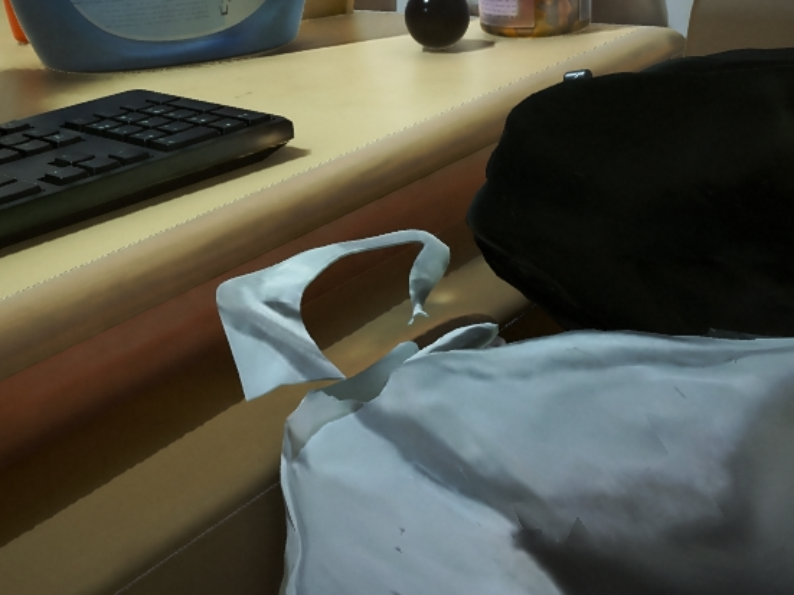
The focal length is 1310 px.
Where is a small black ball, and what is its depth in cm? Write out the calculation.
Position in the image: (444, 18)
Edge pixels: (405, 15), (469, 15)
Apparent size = 469 - 405 = 64 px
Physical size ≈ 4.7 cm
Distance from the camera = focal length × physical size / apparent size = 1310 × 4.7 / 64 = 96.2 cm
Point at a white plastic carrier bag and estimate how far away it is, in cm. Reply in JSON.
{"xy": [494, 487], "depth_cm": 46.3}
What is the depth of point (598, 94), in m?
0.459
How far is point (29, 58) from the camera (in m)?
1.048
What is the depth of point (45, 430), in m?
0.581
